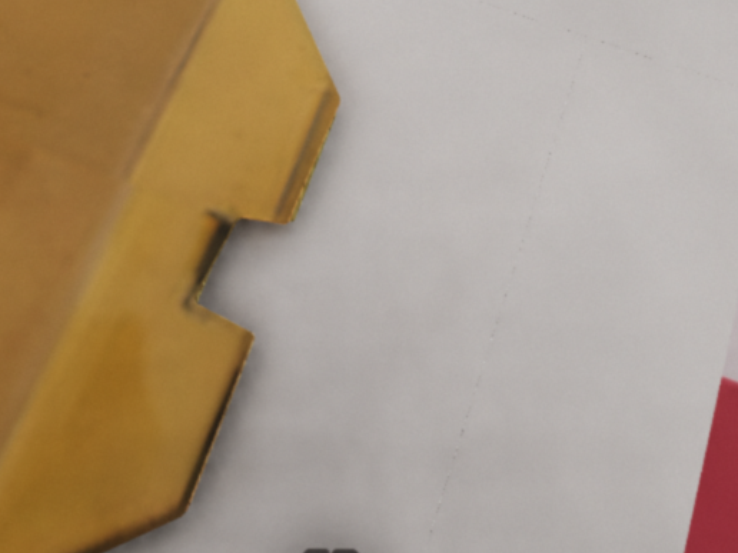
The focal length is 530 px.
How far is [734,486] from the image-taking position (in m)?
0.421

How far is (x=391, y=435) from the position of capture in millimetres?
115

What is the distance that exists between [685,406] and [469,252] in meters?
0.056

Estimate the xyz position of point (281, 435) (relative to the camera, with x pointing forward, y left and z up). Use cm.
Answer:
(11.4, 1.9, -3.3)

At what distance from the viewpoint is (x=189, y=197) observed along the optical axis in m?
0.116

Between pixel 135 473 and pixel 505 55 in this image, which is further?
pixel 505 55

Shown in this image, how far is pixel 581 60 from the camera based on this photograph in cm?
13.5

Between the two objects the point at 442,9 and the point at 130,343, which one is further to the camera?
the point at 442,9

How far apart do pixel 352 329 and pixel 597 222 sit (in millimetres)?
62

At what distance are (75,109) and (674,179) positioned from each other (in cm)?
14.3

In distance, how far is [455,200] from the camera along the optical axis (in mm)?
126

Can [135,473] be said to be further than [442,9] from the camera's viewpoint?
No

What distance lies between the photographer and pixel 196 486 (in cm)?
10.7

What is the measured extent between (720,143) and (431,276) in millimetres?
78

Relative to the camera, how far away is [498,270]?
0.124m

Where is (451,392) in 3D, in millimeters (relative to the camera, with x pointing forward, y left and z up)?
(118, -17, -25)

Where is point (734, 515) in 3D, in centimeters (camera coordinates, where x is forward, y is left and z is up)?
(41.7, -26.3, -17.2)

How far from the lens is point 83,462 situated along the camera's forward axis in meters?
0.105

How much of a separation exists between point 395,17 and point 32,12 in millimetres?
91

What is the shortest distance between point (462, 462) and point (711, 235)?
0.256ft

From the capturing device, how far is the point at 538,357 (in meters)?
0.121
